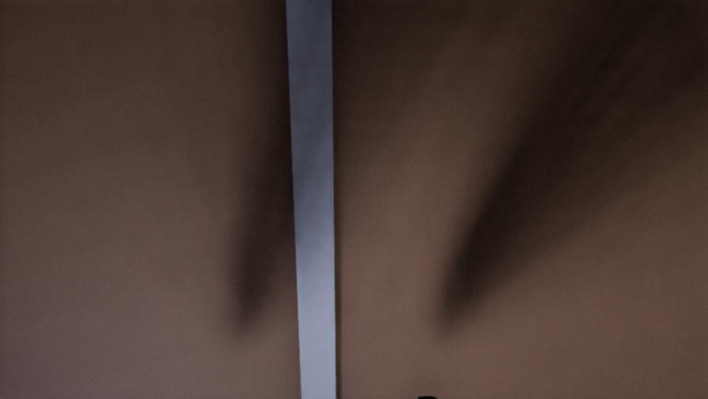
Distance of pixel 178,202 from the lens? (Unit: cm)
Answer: Approximately 10.6cm
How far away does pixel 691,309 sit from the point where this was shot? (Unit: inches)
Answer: Approximately 4.7in
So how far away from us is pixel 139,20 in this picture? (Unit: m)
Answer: Approximately 0.094m
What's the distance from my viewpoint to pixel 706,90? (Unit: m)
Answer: Approximately 0.103m
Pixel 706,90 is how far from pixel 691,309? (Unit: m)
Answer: Approximately 0.040m
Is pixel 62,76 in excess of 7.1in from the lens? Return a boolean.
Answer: False
